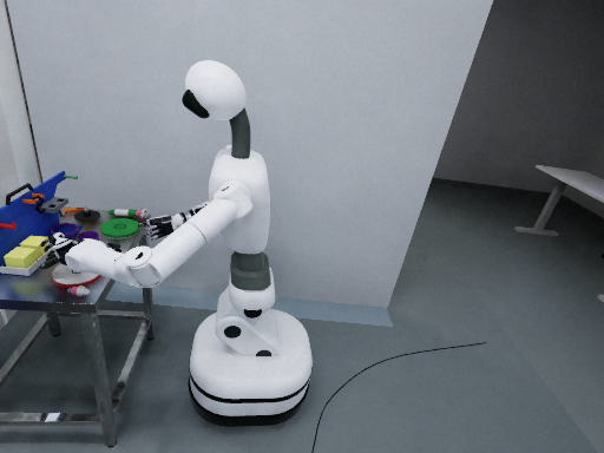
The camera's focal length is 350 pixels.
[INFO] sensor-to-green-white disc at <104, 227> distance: 1.40 metres
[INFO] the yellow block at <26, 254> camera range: 1.11 metres
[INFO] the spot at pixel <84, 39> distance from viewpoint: 1.61 metres
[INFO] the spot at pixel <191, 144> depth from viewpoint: 1.85 metres
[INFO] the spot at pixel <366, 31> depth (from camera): 1.63 metres
